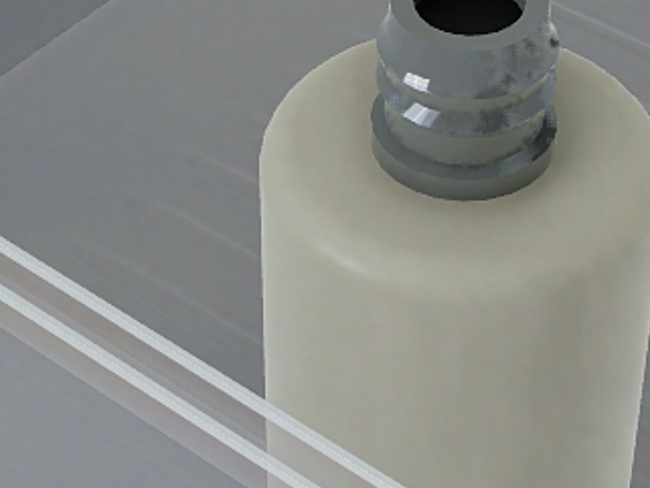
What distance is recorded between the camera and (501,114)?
0.161 m

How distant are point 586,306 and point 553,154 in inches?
0.45

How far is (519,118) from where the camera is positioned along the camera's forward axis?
0.531ft

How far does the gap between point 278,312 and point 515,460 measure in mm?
20

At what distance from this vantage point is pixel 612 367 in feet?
0.564

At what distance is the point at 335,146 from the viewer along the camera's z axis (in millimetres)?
169

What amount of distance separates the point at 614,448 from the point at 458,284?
26mm

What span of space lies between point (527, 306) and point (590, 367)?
10 mm

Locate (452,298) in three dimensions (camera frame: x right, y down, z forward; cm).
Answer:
(0.9, 0.4, 16.1)

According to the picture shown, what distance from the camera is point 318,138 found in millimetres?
170

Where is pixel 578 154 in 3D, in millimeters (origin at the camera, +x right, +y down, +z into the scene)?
(18, -6, 169)

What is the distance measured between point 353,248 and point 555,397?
0.019 metres

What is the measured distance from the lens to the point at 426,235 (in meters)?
0.163

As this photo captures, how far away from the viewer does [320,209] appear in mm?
165

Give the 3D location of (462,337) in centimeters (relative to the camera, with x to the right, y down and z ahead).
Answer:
(0.9, 0.6, 16.3)

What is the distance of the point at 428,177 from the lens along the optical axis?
0.164m

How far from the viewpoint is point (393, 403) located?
16.9 cm
